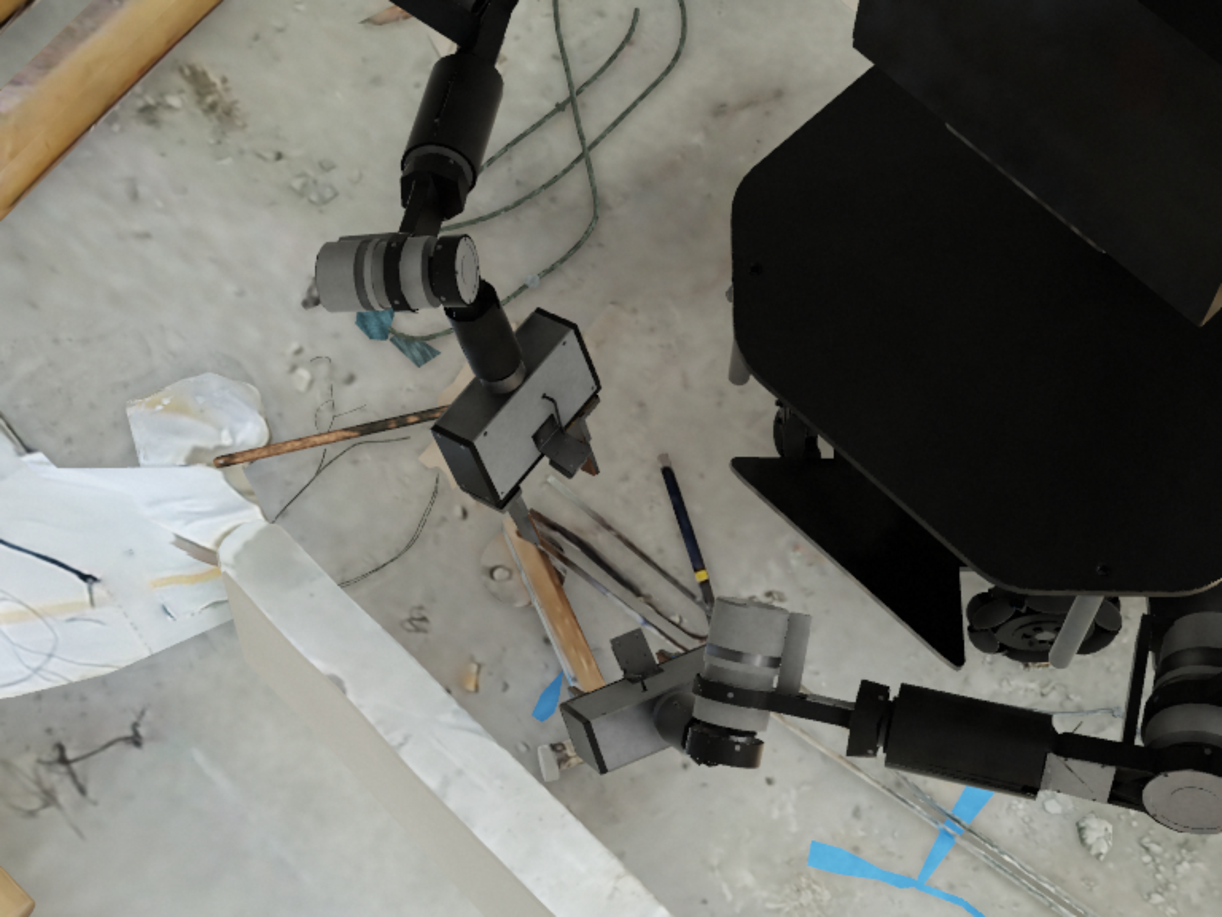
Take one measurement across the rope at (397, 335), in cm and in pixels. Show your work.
Physical size ≈ 8.0 cm
Endpoints: (355, 322), (434, 347)
Size in the image = sqrt((434 - 355)^2 + (347 - 322)^2) = 83 px
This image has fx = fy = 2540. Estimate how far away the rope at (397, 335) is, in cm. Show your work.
Depth = focal length * physical size / size in the image = 2540 * 8.0 / 83 = 244.8 cm
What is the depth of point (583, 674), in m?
2.263
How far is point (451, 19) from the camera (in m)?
2.118
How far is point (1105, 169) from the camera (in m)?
1.708
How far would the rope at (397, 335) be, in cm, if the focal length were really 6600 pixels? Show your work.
Depth = focal length * physical size / size in the image = 6600 * 8.0 / 83 = 636.1 cm
